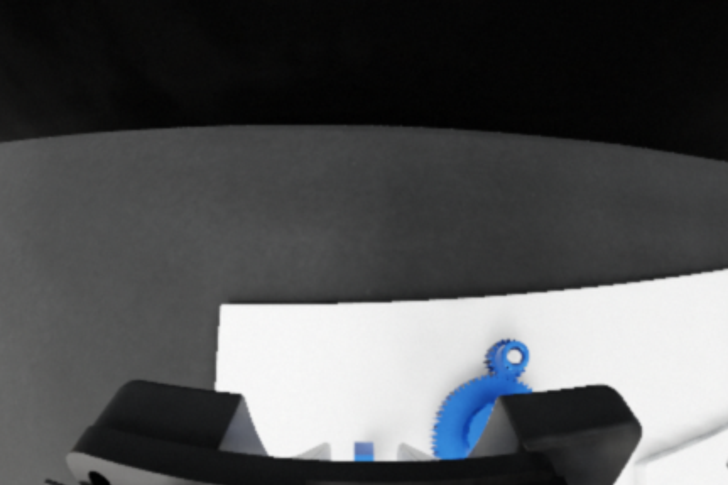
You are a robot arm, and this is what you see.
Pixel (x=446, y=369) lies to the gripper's right.
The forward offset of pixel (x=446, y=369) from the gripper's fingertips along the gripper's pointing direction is 0.06 m.
